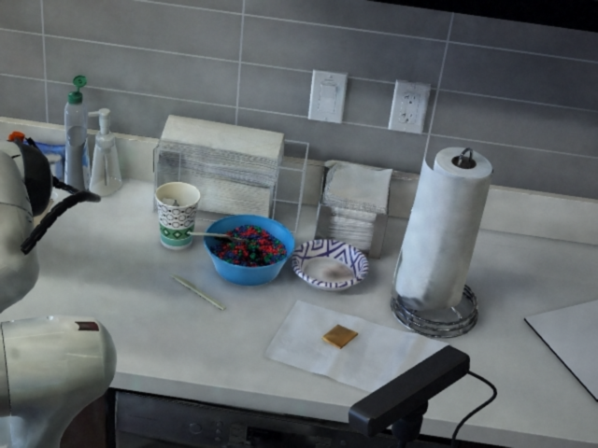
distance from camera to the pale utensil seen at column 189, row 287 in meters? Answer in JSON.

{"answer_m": 1.89}

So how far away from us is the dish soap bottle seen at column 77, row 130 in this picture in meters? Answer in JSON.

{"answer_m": 2.03}

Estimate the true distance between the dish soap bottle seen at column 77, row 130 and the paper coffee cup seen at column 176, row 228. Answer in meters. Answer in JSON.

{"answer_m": 0.30}

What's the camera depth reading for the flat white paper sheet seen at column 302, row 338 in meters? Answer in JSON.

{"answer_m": 1.81}

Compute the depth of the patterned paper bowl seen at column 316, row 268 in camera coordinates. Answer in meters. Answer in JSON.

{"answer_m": 1.98}

